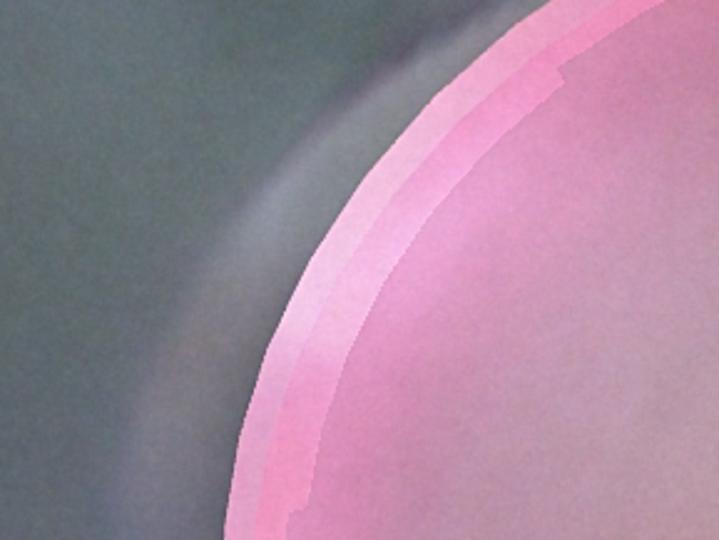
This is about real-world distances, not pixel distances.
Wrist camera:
[INFO] the point at 667,33 distance from the point at 384,230: 42 mm
[INFO] distance from camera to the point at 289,441: 198 mm
[INFO] less depth (the point at 667,33 vs the point at 707,294): the point at 667,33
[INFO] estimated depth of the point at 384,230: 188 mm
[INFO] the point at 75,474 depth estimate: 239 mm
[INFO] the point at 528,95 distance to camera: 185 mm
